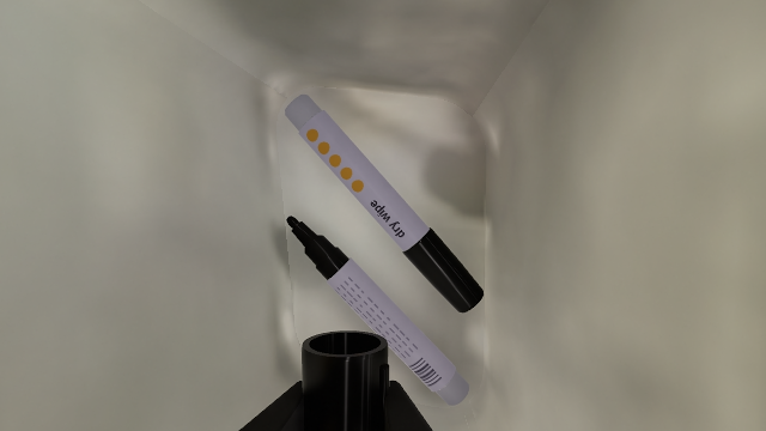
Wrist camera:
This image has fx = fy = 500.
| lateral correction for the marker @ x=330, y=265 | left |
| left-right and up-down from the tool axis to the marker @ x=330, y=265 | left: 1.6 centimetres and down: 1.7 centimetres |
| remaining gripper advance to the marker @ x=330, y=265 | 11.9 centimetres |
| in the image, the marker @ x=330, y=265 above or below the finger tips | above |
